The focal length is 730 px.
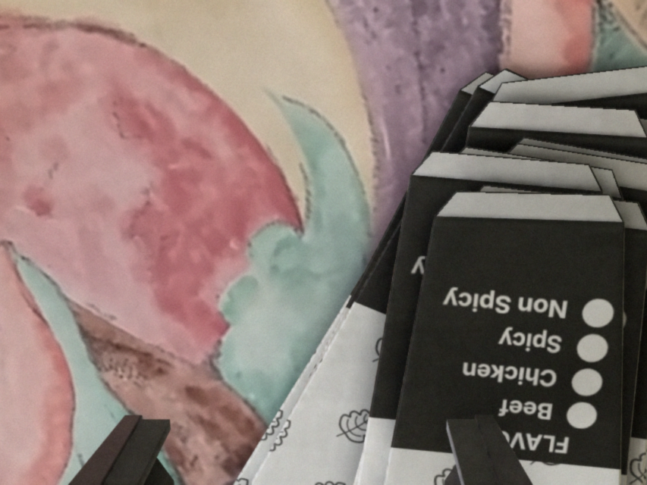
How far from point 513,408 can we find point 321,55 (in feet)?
0.42

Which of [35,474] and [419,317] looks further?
[35,474]

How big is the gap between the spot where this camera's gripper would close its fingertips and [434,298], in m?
0.05

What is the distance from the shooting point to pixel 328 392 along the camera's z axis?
25.7 centimetres

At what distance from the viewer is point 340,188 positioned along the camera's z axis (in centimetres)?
24.4

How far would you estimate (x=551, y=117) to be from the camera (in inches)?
8.39

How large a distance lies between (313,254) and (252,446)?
0.261ft

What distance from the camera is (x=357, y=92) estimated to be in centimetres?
23.5

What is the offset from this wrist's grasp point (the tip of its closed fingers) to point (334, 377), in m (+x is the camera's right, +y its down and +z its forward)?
(0.008, -0.007, 0.050)

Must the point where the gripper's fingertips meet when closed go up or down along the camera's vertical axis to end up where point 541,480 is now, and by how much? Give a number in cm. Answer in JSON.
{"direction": "down", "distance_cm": 2.2}

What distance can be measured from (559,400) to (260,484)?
114mm

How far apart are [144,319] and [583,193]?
15.7 centimetres

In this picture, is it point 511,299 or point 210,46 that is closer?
point 511,299

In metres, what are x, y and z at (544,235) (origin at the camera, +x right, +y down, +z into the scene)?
(0.064, -0.002, 0.210)

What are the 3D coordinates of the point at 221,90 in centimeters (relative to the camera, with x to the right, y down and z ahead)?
(-3.3, -5.0, 24.0)

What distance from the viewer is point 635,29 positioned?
0.719 ft

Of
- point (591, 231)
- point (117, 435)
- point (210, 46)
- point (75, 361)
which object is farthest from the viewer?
point (75, 361)

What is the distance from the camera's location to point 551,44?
223mm

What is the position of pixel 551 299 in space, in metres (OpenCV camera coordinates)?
(0.068, 0.017, 0.215)

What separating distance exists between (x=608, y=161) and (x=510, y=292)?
0.05 meters

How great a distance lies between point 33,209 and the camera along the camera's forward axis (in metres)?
0.26

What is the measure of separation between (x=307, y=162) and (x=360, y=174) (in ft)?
0.06

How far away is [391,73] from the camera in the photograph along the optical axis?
232mm

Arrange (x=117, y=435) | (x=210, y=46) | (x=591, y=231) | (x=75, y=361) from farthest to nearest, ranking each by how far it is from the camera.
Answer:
(x=75, y=361), (x=210, y=46), (x=591, y=231), (x=117, y=435)

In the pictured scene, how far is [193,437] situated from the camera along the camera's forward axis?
276mm

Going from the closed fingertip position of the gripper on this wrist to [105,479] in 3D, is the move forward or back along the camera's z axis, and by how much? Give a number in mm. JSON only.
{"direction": "back", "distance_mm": 39}

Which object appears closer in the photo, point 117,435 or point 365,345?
point 117,435
